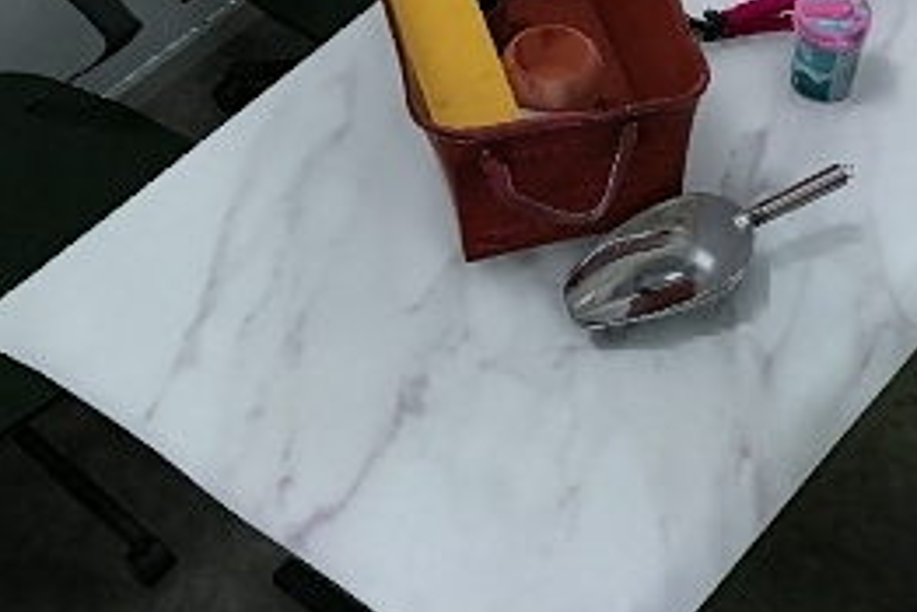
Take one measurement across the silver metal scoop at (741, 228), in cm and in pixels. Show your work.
Physical span: about 25.9 cm
Opposite edges: (564, 300), (842, 188)
Span in pixels = sqrt((842 - 564)^2 + (300 - 188)^2) = 300 px
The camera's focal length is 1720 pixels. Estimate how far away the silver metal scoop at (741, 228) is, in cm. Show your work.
Distance = focal length * physical span / span in pixels = 1720 * 25.9 / 300 = 148.5 cm
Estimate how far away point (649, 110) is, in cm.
140.6
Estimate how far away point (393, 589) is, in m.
1.297
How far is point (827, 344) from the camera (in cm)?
145.7
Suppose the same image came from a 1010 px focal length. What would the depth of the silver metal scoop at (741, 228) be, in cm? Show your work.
Distance = focal length * physical span / span in pixels = 1010 * 25.9 / 300 = 87.2 cm
